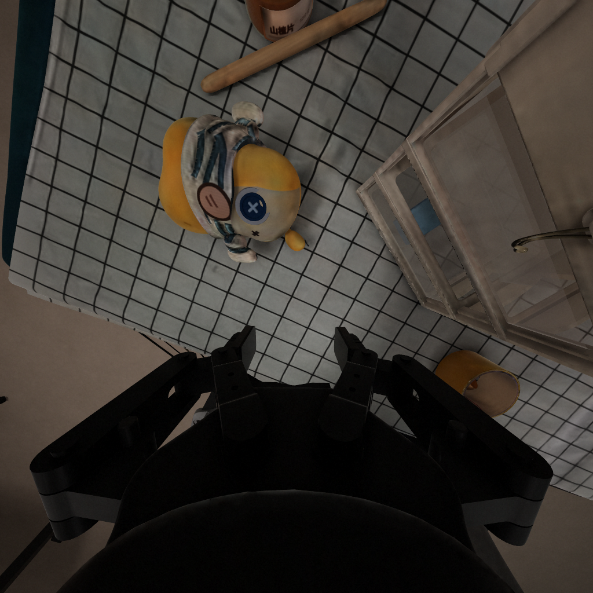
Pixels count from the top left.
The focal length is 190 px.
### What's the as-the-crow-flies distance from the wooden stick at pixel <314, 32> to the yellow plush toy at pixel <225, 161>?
My estimate is 20.8 cm.

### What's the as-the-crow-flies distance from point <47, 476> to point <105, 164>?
My estimate is 38.2 cm.

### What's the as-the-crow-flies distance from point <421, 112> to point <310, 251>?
My estimate is 23.1 cm.

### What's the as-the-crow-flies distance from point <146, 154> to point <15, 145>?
My estimate is 18.1 cm.

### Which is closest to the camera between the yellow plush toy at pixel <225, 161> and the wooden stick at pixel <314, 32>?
Should be the yellow plush toy.

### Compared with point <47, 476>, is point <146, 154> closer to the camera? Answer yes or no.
No

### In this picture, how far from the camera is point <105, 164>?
Looks like 27.1 cm.

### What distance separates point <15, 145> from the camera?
Its depth is about 26.7 cm.

